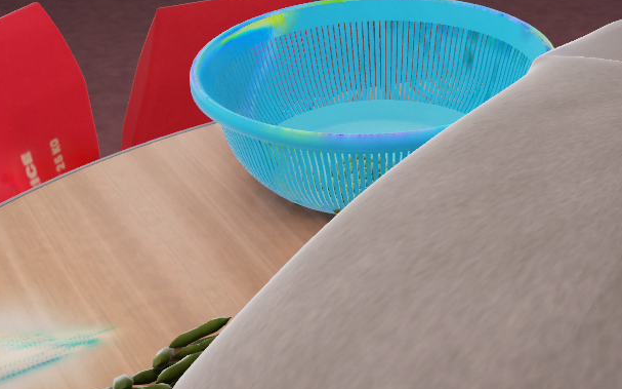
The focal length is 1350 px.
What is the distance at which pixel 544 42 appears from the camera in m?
1.056

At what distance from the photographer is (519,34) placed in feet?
3.591

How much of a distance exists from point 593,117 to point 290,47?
52.6 cm

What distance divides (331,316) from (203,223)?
41.7 centimetres

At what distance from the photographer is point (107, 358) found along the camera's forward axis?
86.8 centimetres

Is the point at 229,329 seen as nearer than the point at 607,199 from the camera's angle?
No

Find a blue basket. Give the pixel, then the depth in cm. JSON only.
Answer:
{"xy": [258, 117], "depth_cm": 112.8}

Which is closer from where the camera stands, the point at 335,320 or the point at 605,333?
the point at 605,333

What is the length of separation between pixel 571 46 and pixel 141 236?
1.201 feet

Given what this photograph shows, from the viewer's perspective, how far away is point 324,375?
1.947 ft

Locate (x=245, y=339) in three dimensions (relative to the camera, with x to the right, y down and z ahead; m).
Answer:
(-0.032, 0.071, 0.661)

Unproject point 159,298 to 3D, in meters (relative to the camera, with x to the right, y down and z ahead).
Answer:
(-0.104, 0.071, 0.929)

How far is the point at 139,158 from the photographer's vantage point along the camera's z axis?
1.126 metres

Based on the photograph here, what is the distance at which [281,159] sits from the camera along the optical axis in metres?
0.976

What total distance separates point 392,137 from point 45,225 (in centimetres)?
28.7

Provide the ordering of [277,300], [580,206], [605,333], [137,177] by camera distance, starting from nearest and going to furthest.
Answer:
[605,333] < [580,206] < [277,300] < [137,177]

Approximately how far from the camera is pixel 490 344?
0.556 metres

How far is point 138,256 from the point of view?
982 millimetres
